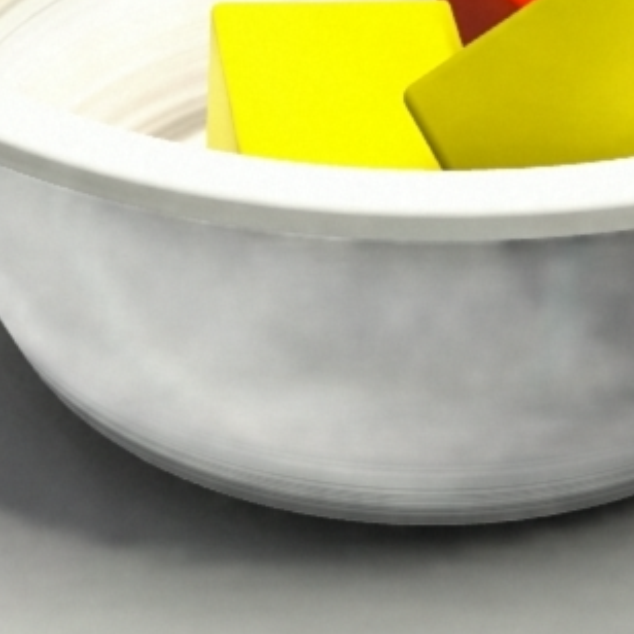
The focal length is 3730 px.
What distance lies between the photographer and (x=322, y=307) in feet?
1.24

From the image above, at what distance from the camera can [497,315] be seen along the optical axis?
1.236 ft

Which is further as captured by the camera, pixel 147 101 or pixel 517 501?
pixel 147 101

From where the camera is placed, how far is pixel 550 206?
35.3 cm

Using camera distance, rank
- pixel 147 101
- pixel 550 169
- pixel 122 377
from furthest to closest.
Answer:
pixel 147 101 → pixel 122 377 → pixel 550 169

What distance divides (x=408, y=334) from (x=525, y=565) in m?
0.04

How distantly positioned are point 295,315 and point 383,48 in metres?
0.06

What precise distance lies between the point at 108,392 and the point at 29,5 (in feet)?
0.25

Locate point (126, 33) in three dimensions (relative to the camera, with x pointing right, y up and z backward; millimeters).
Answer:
(-24, 36, -474)

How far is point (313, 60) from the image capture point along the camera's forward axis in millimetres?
425

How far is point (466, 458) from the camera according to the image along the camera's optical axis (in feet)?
1.30

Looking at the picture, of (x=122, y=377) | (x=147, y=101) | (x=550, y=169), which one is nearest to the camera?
(x=550, y=169)

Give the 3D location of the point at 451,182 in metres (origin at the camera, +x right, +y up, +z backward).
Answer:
(0.013, 0.013, -0.356)

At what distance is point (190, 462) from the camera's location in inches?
16.11

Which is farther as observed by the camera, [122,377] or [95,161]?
[122,377]

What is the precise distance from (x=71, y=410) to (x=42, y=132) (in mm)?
73

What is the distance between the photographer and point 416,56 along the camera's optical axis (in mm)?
427

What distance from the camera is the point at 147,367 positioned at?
15.56 inches

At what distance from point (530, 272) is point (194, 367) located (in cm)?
4.0

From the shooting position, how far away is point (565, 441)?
1.296 ft

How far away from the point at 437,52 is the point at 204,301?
6.0cm

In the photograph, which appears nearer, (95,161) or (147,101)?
(95,161)

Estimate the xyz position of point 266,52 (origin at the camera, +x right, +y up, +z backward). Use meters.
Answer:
(-0.006, 0.030, -0.426)
